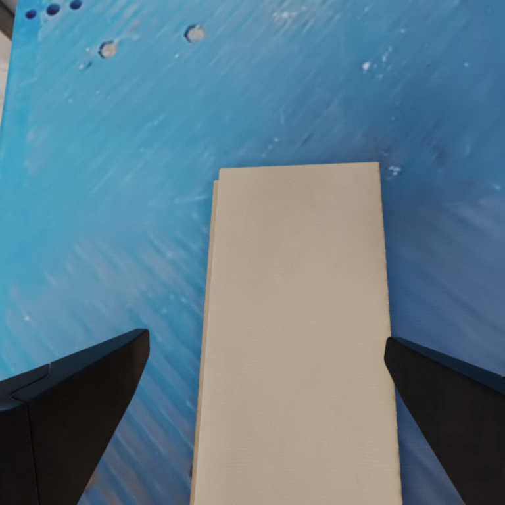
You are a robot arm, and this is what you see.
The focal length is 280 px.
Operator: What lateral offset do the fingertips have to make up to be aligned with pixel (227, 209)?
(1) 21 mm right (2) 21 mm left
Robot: (2) 21 mm left
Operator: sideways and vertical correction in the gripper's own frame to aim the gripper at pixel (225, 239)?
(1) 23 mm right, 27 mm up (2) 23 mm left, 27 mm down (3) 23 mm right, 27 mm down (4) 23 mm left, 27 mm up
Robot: (4) 23 mm left, 27 mm up
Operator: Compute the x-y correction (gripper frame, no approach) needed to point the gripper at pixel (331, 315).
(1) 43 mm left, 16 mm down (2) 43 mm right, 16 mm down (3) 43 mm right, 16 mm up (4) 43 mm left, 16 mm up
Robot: (2) 43 mm right, 16 mm down
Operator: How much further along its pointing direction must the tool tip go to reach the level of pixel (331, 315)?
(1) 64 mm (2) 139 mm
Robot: (1) 64 mm
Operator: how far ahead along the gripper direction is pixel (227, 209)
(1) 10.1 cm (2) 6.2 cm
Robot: (1) 10.1 cm
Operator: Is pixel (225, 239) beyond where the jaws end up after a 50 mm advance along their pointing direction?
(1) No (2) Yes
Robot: (2) Yes
